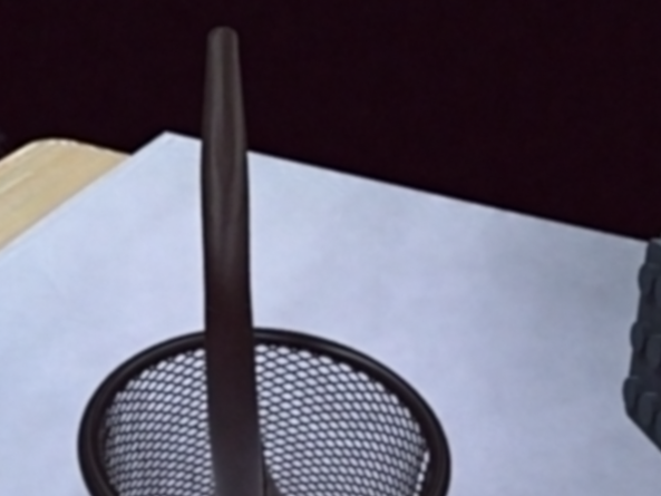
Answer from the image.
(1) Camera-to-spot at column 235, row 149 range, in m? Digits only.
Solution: 0.11
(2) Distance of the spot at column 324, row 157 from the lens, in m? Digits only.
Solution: 1.39
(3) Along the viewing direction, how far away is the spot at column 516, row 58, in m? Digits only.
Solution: 1.27
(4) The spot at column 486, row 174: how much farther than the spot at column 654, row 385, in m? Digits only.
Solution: 1.24
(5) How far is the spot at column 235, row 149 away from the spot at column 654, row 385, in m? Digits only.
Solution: 0.05
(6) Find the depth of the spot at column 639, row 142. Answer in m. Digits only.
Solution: 1.28
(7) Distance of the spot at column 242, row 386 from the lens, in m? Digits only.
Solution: 0.11
